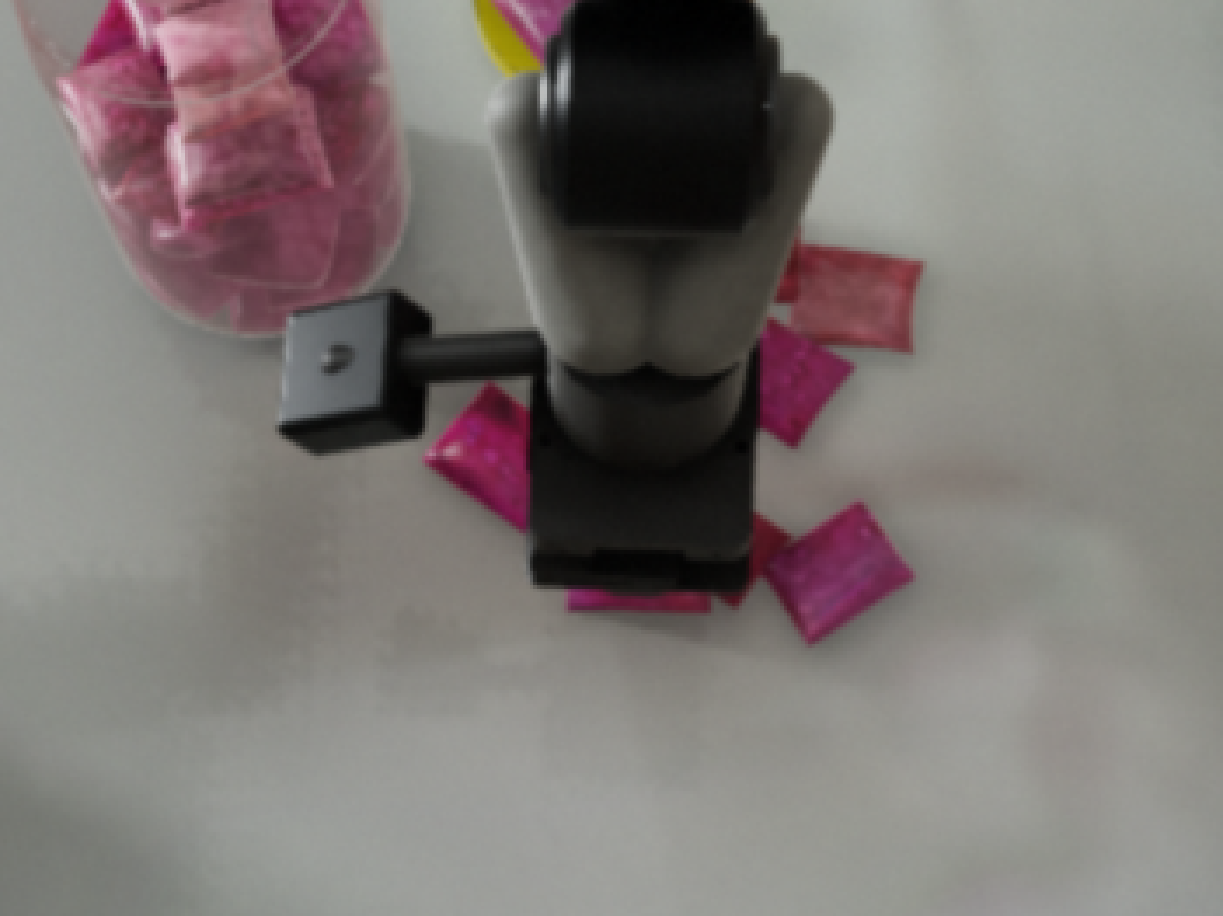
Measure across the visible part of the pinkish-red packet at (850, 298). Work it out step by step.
True size ≈ 4.1 cm
Opposite edges: (802, 291), (912, 308)
Apparent size = sqrt((912 - 802)^2 + (308 - 291)^2) = 111 px
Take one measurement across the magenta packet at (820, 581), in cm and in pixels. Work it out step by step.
True size ≈ 4.6 cm
Opposite edges: (784, 606), (888, 537)
Apparent size = sqrt((888 - 784)^2 + (606 - 537)^2) = 125 px
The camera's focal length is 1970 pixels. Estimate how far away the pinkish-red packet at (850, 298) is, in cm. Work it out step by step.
Distance = focal length * true size / apparent size = 1970 * 4.1 / 111 = 72.8 cm
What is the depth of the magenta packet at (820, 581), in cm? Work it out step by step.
Distance = focal length * true size / apparent size = 1970 * 4.6 / 125 = 72.5 cm
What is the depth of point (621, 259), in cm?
51.3
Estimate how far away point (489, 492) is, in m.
0.741
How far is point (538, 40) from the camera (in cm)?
79.4
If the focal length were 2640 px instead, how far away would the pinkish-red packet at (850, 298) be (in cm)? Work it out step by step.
Distance = focal length * true size / apparent size = 2640 * 4.1 / 111 = 97.5 cm
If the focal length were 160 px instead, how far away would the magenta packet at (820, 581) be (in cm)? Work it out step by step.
Distance = focal length * true size / apparent size = 160 * 4.6 / 125 = 5.9 cm
